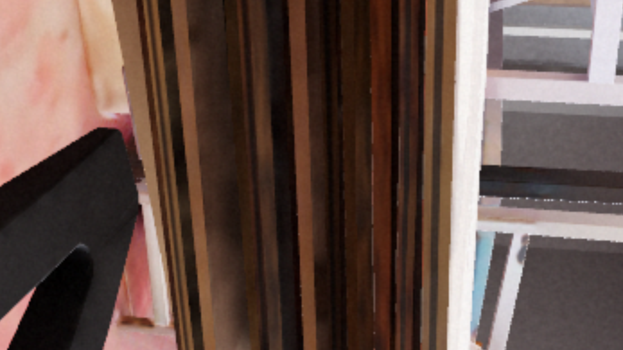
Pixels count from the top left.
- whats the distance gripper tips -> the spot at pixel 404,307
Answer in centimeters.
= 4.0
